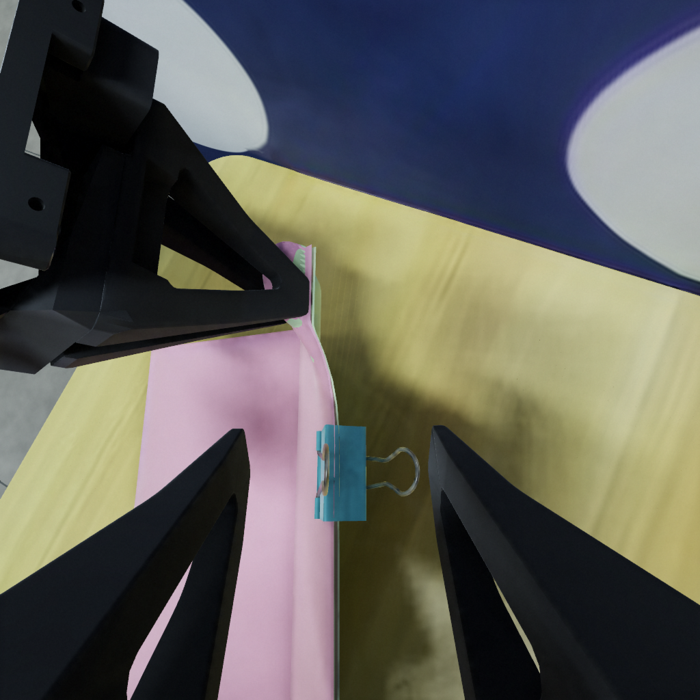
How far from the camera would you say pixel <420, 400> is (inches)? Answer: Around 11.1 inches.
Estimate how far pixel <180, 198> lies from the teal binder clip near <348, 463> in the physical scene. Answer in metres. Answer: Around 0.103 metres.
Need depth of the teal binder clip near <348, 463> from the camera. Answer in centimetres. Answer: The camera is 17.3 centimetres from the teal binder clip near <348, 463>.
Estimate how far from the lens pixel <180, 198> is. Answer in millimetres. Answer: I'd estimate 151 millimetres.
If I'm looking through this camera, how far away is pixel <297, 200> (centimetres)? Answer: Somewhere near 33.6 centimetres.
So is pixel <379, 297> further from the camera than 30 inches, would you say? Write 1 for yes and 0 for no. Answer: 0
